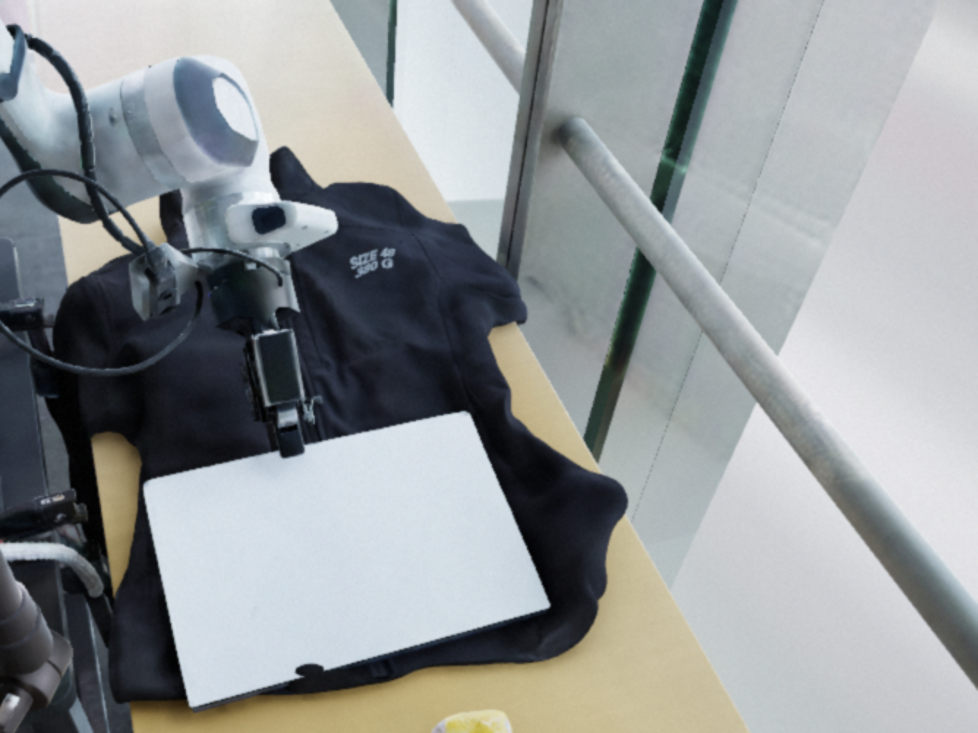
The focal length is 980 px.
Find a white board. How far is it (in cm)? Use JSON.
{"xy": [305, 581], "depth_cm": 80.4}
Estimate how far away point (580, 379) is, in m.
1.37
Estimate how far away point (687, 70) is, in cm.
103.4
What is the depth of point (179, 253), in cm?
80.6
